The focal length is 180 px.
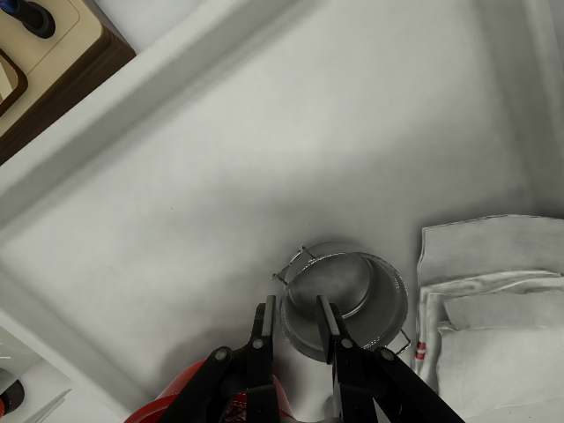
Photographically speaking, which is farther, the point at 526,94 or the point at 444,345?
the point at 444,345

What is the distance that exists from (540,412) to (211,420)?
41.1 cm

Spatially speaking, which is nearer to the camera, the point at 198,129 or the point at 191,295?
the point at 198,129

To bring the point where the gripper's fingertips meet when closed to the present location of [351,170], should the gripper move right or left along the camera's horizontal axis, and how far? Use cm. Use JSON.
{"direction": "right", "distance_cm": 4.7}

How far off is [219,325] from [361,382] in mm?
148

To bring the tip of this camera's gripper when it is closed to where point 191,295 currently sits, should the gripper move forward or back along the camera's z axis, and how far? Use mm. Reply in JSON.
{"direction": "forward", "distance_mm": 32}

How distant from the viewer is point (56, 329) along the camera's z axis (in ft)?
0.540

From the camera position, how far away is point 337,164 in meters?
0.152

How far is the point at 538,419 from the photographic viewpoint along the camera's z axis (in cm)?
22.8

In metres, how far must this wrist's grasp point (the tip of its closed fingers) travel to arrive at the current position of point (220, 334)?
0.100

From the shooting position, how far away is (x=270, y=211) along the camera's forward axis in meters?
0.159

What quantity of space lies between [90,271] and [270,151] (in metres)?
0.197

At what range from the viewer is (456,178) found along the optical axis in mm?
158

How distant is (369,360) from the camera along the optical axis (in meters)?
0.095

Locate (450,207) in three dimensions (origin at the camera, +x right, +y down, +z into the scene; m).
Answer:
(0.152, -0.004, 0.164)

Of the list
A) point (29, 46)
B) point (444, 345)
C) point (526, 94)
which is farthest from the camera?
point (444, 345)

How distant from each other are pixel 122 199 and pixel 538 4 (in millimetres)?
311

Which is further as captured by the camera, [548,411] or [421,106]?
[548,411]

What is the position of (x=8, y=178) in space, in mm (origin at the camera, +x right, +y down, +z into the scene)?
(-181, -22, 121)

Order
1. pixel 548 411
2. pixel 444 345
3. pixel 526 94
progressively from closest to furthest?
pixel 526 94 → pixel 444 345 → pixel 548 411

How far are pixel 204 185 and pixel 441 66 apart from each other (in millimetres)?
206

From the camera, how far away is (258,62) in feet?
0.435

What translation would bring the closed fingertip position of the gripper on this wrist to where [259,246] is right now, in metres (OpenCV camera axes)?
(-0.032, -0.042, 0.022)

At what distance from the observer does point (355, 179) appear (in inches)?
6.10

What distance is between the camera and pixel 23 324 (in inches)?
5.97

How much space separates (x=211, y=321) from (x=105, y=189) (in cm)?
15.2

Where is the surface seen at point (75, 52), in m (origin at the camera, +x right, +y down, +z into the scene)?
(-0.123, -0.095, 0.109)
